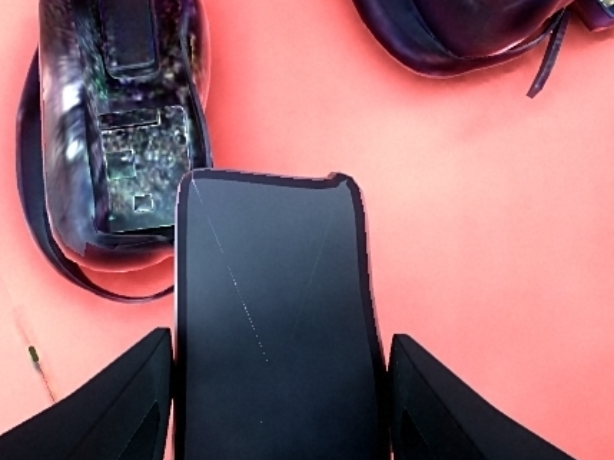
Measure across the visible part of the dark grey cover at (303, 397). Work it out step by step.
True span ≈ 4.1 cm
Edges: (173, 397), (387, 397)
Span in the image = 387 - 173 = 214 px
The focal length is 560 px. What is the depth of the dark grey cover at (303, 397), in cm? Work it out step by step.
Distance = focal length * true span / span in the image = 560 * 4.1 / 214 = 10.7 cm
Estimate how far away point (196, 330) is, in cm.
10.8
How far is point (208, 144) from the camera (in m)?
0.175
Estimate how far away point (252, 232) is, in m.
0.110
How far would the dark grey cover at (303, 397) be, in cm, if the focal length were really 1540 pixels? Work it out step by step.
Distance = focal length * true span / span in the image = 1540 * 4.1 / 214 = 29.5 cm
